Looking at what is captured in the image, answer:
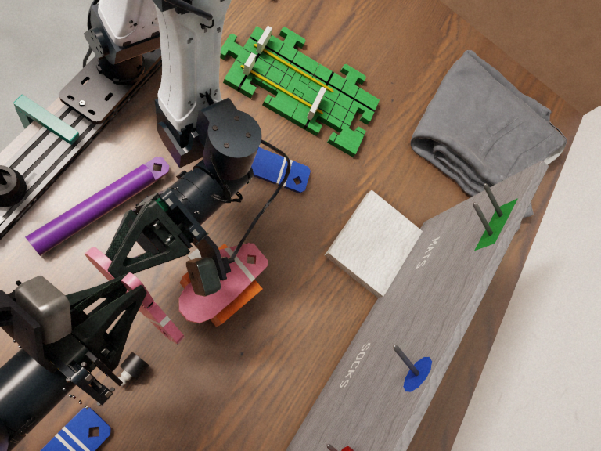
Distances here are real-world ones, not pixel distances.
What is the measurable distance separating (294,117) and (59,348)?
0.563 meters

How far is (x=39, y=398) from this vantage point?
0.416 m

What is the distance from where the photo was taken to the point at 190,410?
696mm

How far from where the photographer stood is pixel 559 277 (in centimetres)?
82.7

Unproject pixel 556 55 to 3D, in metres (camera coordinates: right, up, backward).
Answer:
(0.531, 0.353, -1.028)

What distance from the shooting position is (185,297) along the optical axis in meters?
0.669

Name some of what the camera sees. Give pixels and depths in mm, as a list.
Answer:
- purple cylinder [47,232]: 674 mm
- rack [406,336]: 629 mm
- puzzle mat [340,112]: 893 mm
- pink mitten cutout [174,332]: 543 mm
- folded grey trousers [466,144]: 920 mm

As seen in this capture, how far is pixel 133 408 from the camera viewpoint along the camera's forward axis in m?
0.675

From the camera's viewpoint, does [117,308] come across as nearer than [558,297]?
Yes

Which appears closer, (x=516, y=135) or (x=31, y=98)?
(x=516, y=135)

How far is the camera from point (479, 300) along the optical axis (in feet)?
1.812

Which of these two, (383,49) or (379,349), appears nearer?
(379,349)

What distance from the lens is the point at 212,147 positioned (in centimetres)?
51.4

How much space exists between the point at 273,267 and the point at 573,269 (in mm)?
487

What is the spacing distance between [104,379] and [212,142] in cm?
38.0

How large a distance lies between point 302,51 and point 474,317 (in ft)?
1.888

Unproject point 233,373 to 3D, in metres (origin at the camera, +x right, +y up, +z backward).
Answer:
(-0.098, -0.216, -0.728)

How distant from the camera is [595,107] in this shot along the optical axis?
3.533 feet
